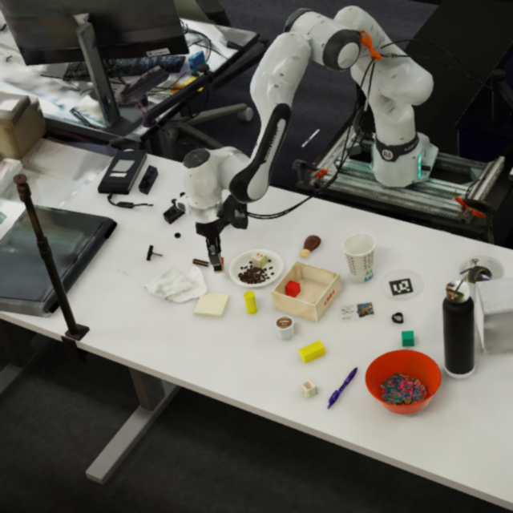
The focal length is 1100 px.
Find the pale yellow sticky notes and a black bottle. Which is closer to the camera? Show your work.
Pale yellow sticky notes: at (203, 304), depth ≈ 292.1 cm
Black bottle: at (454, 353), depth ≈ 257.1 cm
Compare the depths: 257.1 < 292.1
Closer to the camera: black bottle
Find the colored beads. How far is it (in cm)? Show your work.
Position in the image: (397, 389)
Endpoints: (382, 388), (424, 388)
Span in the image = 424 − 382 = 42 px
Actual span ≈ 9.9 cm
Depth = focal length × actual span ÷ span in the image = 1100 × 9.9 ÷ 42 = 259.3 cm
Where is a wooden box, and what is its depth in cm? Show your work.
Position in the image: (313, 306)
Endpoints: (278, 282), (335, 300)
Span in the image = √((335 − 278)² + (300 − 282)²) = 60 px
Actual span ≈ 15.4 cm
Depth = focal length × actual span ÷ span in the image = 1100 × 15.4 ÷ 60 = 282.3 cm
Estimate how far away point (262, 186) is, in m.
2.703
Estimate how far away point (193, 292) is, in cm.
296.7
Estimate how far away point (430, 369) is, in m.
2.602
